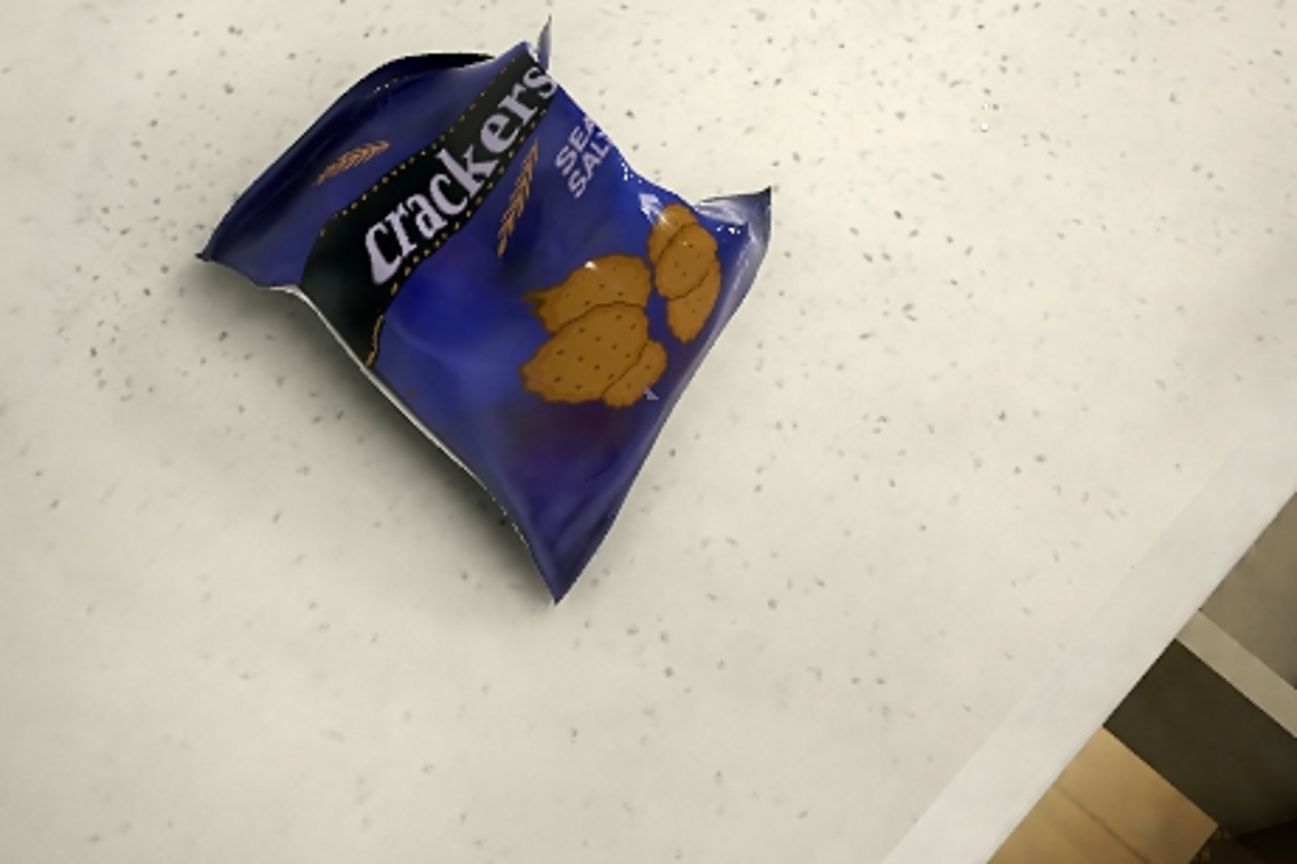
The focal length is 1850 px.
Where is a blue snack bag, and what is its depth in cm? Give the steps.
Location: (544, 336)
Endpoints: (347, 90), (674, 407)
Apparent span = √((674 - 347)² + (407 - 90)²) = 455 px
Actual span ≈ 12.5 cm
Depth = focal length · actual span / apparent span = 1850 · 12.5 / 455 = 50.8 cm
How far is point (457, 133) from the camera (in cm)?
48.6
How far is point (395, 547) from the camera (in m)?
0.515
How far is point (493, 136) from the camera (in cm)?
47.9
